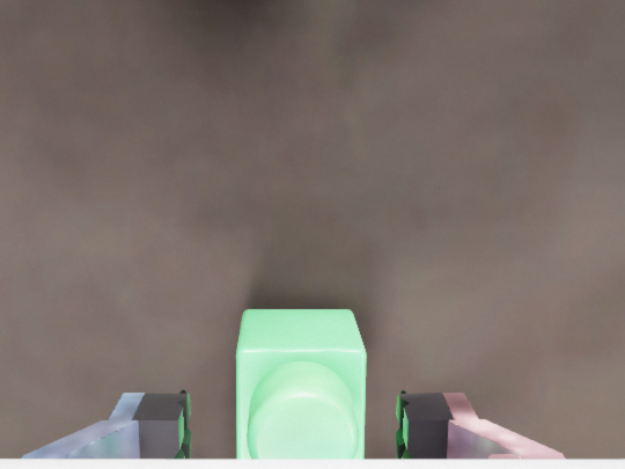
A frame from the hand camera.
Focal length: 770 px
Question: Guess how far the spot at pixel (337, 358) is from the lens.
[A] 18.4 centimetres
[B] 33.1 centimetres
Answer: [A] 18.4 centimetres

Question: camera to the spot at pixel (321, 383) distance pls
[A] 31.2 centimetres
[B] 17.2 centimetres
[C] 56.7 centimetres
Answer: [B] 17.2 centimetres

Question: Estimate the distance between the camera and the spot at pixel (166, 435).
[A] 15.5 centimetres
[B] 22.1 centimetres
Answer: [A] 15.5 centimetres

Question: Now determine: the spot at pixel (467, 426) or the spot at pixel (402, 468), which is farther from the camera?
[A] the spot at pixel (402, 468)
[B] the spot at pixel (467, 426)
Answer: [B] the spot at pixel (467, 426)

